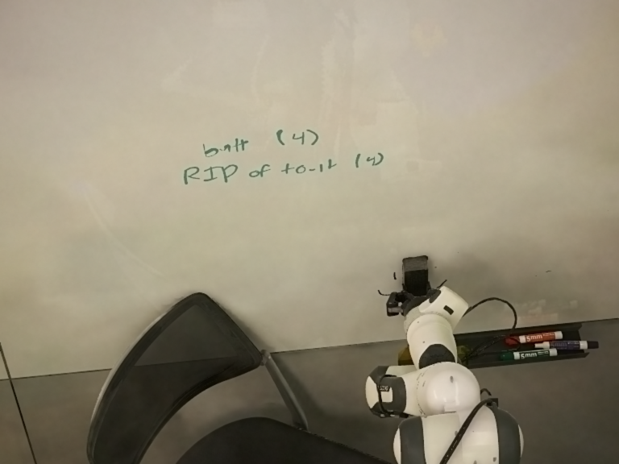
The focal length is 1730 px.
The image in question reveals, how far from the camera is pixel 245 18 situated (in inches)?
115.05

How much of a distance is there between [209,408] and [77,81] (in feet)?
3.608

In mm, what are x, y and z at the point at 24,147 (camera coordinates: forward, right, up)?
(3117, -514, 154)

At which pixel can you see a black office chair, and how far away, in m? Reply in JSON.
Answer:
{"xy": [222, 353], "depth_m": 3.623}

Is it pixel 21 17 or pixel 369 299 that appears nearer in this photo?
pixel 21 17

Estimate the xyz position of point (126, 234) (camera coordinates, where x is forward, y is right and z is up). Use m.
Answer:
(3.338, -0.355, -0.004)

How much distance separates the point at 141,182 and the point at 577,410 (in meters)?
1.340

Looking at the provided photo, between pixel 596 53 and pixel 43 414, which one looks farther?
pixel 43 414

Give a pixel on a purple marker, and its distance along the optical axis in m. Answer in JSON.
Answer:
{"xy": [548, 345], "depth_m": 3.707}

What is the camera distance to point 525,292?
3.630m

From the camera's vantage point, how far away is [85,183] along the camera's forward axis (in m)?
3.210

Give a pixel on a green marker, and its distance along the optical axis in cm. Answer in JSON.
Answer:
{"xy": [517, 355], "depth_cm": 369.3}

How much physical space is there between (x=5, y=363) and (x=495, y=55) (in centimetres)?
128.7

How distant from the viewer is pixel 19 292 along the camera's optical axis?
3455 millimetres

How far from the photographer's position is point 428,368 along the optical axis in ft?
9.981

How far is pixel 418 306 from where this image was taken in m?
3.334

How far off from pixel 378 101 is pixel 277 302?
0.619m

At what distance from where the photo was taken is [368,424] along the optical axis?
13.071 ft

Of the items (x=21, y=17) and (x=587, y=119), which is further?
(x=587, y=119)

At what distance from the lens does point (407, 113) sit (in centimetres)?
314.6
